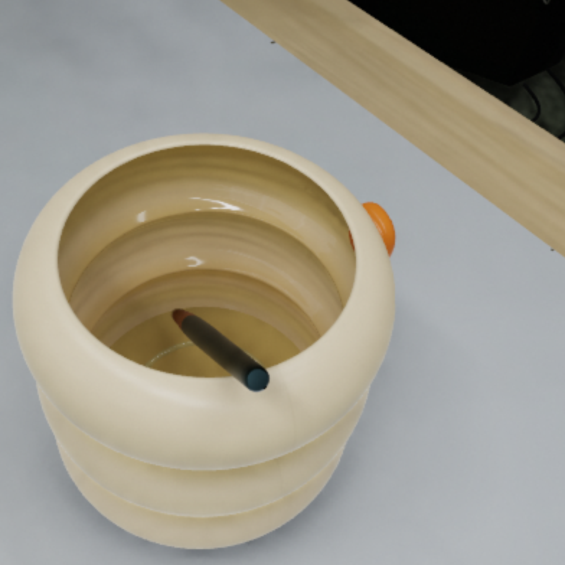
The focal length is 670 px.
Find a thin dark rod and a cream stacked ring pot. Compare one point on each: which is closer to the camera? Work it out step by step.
Thin dark rod: at (208, 343), depth ≈ 17.0 cm
Cream stacked ring pot: at (178, 412), depth ≈ 14.8 cm
Comparison: 14.8 < 17.0
Closer to the camera: cream stacked ring pot
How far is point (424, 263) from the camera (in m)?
0.303
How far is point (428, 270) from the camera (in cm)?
30.1
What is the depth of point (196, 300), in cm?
27.5
